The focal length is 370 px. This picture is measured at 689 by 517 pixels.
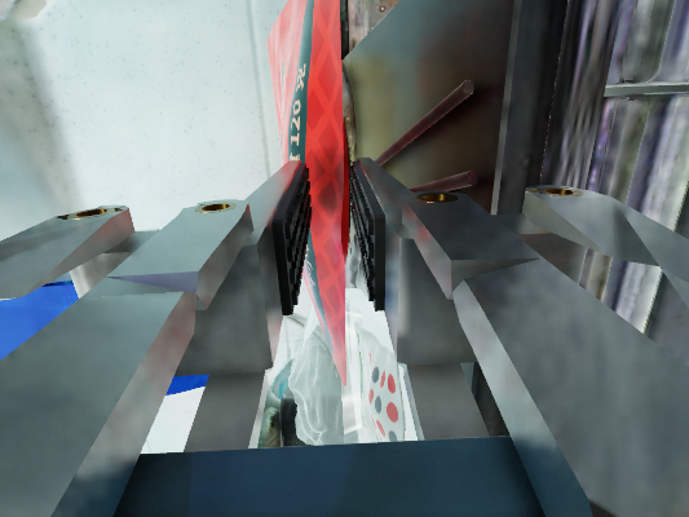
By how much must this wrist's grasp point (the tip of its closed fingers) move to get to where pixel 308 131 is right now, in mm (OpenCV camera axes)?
(-9, -24, 5)

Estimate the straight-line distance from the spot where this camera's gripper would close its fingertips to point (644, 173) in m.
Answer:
0.122

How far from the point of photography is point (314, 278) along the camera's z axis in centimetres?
16.8

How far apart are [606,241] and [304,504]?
4.2 cm

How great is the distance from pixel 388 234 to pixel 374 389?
237mm

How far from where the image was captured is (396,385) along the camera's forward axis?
0.782 feet

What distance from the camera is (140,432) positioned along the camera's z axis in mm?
20

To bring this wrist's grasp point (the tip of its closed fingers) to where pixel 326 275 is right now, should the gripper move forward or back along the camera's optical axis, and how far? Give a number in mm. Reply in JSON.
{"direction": "forward", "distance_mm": 22}

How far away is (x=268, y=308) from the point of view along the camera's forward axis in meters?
0.059

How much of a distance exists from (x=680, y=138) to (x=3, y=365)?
0.626 ft

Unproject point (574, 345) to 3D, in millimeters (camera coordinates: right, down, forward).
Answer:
(13, 5, 21)

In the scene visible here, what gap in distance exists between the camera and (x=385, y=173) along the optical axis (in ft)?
0.331

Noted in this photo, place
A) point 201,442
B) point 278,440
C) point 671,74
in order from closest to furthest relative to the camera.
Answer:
point 201,442 < point 671,74 < point 278,440

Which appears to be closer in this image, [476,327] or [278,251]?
[476,327]

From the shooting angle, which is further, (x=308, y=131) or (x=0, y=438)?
(x=308, y=131)

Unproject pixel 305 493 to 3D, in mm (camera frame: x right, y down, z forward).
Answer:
(-2, 12, 19)

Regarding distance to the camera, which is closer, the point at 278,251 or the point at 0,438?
the point at 0,438

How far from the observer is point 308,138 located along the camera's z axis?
0.140m

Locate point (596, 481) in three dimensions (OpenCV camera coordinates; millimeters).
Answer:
(9, 8, 14)

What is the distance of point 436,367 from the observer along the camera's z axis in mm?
61

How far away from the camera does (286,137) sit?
0.158m

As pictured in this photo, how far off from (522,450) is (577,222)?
36 millimetres

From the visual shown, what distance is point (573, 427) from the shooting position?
1.6 cm

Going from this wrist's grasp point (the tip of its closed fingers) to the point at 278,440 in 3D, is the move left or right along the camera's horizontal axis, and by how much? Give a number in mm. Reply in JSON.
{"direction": "left", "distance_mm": 94}

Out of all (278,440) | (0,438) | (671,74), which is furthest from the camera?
(278,440)
